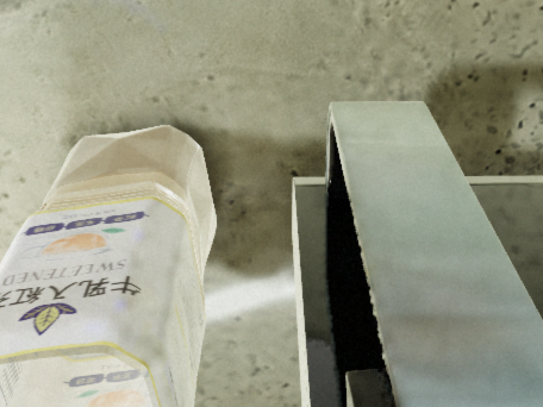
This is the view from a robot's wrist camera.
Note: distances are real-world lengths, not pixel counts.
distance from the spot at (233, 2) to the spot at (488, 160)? 0.124 metres
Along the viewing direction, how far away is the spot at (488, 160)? 0.375 metres
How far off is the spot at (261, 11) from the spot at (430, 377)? 0.227 metres
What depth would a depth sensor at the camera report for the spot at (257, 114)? 0.366 metres
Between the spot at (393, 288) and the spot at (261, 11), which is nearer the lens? The spot at (393, 288)
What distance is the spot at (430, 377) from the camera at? 0.150 metres
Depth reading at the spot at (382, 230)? 0.202 metres
